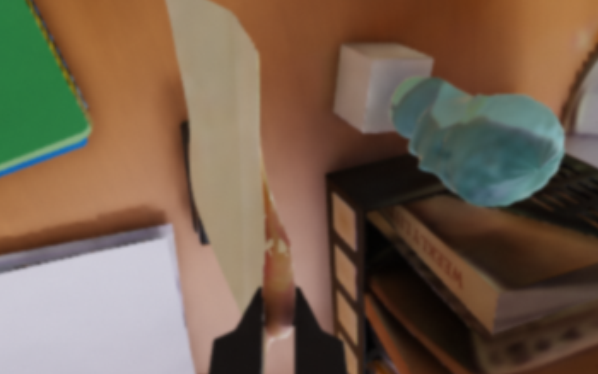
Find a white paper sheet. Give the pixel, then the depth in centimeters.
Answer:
(53,318), 52.9 centimeters

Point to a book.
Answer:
[518,257]

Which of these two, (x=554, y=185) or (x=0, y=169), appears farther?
(x=554, y=185)

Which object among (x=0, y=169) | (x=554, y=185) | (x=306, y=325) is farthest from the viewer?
(x=554, y=185)

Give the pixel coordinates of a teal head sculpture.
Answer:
[525,130]

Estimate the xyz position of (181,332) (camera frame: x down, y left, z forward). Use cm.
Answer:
(16.5, 13.3, 59.4)

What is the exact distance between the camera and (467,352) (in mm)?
440

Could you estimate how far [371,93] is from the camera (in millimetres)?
491

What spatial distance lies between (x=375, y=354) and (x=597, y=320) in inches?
9.72

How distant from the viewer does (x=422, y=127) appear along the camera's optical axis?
418 mm

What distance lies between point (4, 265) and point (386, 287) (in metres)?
0.372

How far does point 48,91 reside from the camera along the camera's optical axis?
425 mm

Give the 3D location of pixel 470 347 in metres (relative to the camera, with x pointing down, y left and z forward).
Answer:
(0.135, -0.143, 0.446)

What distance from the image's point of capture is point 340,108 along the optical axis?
0.544 m

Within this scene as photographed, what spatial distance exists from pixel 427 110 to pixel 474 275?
139mm

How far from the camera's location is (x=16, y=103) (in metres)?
0.420

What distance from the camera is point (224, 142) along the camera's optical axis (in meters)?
0.252

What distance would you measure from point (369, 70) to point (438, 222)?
154 mm

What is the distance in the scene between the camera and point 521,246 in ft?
1.517

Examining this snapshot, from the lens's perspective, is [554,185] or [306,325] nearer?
[306,325]

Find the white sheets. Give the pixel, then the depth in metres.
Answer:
[110, 241], 0.519 metres
